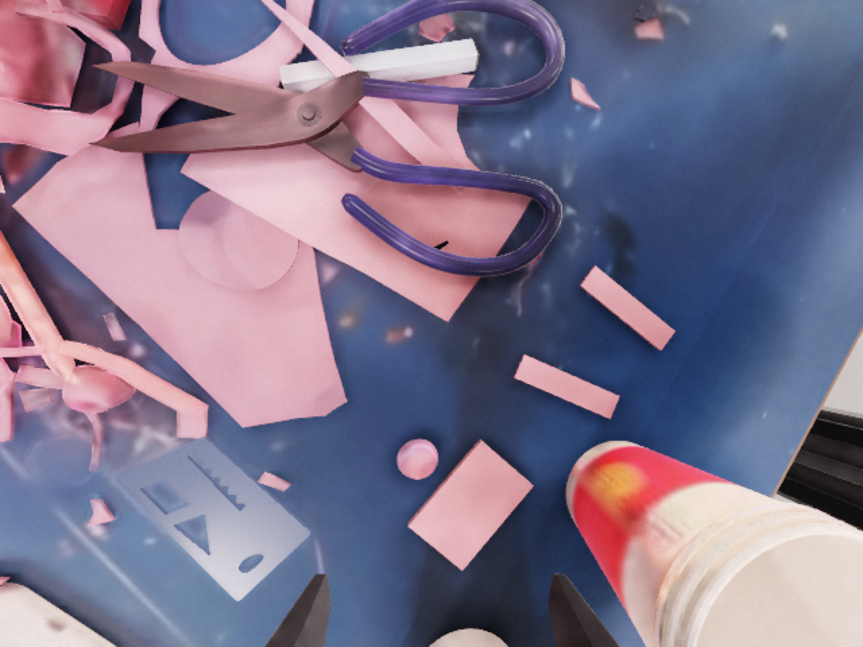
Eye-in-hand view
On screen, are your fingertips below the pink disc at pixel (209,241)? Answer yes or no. Yes.
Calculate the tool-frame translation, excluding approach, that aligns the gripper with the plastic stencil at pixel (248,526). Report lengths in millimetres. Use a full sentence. It's 87 millimeters left and 39 millimeters down in the gripper's frame.
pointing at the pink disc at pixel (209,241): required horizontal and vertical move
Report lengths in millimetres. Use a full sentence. To aim the arm at the pink disc at pixel (209,241), jog it 103 millimeters left and 85 millimeters up.
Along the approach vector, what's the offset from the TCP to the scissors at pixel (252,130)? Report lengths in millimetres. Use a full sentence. The axial distance from the jaws to the scissors at pixel (252,130) is 101 millimeters.
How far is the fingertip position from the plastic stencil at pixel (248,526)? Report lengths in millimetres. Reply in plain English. Straight-line range from the fingertips to the plastic stencil at pixel (248,526): 108 millimeters.
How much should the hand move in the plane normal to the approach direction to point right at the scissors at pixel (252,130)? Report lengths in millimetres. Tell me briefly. Move the gripper 79 millimeters left and 131 millimeters up.
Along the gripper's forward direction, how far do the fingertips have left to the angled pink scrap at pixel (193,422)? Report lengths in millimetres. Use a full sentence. Projected onto the approach axis, the distance from the fingertips to the angled pink scrap at pixel (193,422) comes to 64 millimeters.
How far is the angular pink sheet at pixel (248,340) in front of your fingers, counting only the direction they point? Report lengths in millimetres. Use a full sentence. In the gripper's forward direction, the gap from the tips to the angular pink sheet at pixel (248,340) measures 80 millimeters.
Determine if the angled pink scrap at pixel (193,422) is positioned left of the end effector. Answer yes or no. Yes.
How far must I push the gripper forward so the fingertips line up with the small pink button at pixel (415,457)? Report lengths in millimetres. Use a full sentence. In the pointing direction, the distance still to close between the jaws and the small pink button at pixel (415,457) is 62 millimeters.
